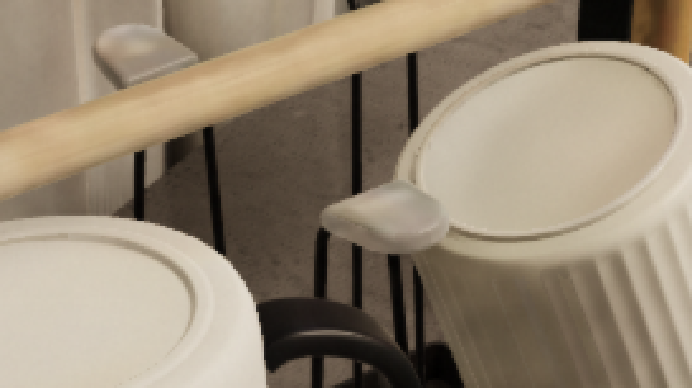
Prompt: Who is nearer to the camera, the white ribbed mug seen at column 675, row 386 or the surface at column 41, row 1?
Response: the white ribbed mug seen at column 675, row 386

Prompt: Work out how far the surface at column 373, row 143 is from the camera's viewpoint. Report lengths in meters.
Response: 0.749 metres

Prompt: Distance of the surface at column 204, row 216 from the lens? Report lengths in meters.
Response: 0.704 metres

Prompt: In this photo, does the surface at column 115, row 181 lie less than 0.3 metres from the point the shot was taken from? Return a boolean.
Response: false

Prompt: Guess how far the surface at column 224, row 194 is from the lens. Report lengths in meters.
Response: 0.717 metres

